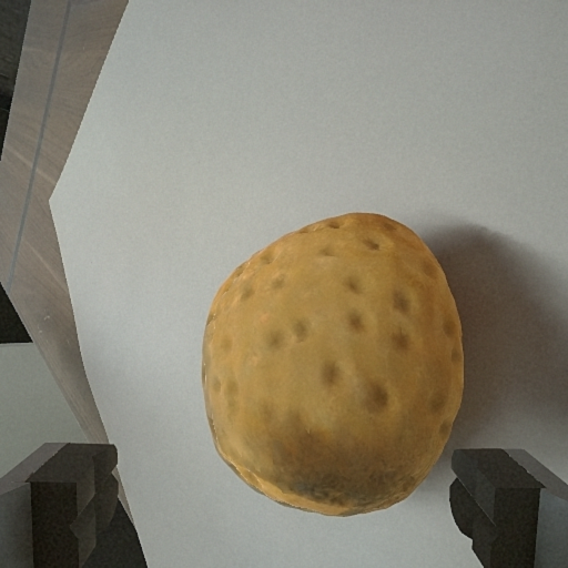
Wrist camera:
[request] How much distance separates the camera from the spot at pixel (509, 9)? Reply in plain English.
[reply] Looking through the camera, the spot at pixel (509, 9) is about 15.4 cm away.
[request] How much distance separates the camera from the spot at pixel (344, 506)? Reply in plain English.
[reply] Looking through the camera, the spot at pixel (344, 506) is about 10.1 cm away.
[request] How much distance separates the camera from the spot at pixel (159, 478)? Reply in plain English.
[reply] Looking through the camera, the spot at pixel (159, 478) is about 28.4 cm away.
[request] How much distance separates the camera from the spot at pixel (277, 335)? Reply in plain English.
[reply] Looking through the camera, the spot at pixel (277, 335) is about 11.2 cm away.
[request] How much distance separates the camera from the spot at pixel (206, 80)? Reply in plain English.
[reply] Looking through the camera, the spot at pixel (206, 80) is about 28.8 cm away.
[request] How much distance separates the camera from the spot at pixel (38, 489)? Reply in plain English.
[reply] Looking through the camera, the spot at pixel (38, 489) is about 6.9 cm away.
